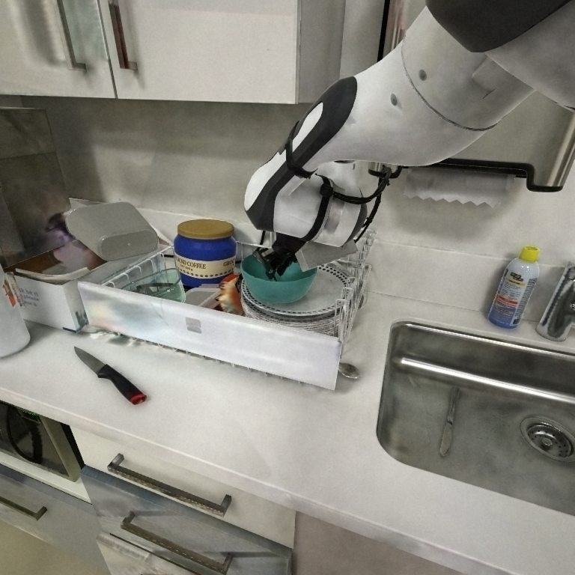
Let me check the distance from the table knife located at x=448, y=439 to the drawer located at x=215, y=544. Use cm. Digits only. 50.3
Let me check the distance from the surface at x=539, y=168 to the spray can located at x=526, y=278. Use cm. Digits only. 29.2
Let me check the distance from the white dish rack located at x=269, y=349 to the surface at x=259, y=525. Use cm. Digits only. 30.0
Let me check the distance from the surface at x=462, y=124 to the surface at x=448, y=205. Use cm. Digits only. 60.9
